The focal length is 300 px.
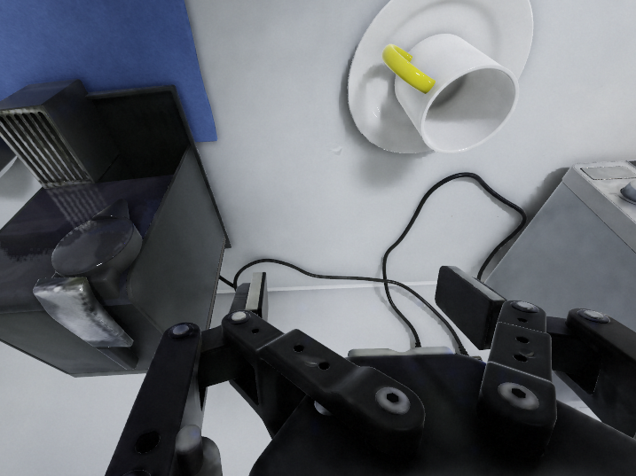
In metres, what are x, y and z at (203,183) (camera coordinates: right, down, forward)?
(-0.173, -0.082, 0.420)

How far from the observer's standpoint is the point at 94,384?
516 millimetres

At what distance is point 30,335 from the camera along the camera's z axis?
0.26 m

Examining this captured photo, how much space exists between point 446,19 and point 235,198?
0.34 m

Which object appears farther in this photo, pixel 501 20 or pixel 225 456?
pixel 225 456

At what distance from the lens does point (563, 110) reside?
414 millimetres

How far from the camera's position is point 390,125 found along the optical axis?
391 millimetres

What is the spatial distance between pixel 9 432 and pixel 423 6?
33.74 inches

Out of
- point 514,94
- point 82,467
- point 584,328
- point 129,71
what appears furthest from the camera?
point 82,467

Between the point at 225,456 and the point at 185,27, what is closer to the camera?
the point at 185,27

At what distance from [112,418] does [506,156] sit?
757mm

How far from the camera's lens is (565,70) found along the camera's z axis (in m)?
0.38

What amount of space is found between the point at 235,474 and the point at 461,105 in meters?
0.59

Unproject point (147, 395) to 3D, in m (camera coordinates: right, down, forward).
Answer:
(-0.042, 0.038, 0.069)

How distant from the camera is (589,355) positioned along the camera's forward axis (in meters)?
0.11

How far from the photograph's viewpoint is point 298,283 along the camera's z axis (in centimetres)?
65.8

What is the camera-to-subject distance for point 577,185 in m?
0.45

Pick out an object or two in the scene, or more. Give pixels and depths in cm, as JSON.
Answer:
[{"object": "blue cloth", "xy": [28, 37], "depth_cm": 27.6}, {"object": "white mug", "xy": [440, 82], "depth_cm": 27.0}, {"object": "black coffee machine", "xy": [51, 289], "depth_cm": 19.9}, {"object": "black power cable", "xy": [511, 204], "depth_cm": 51.5}]
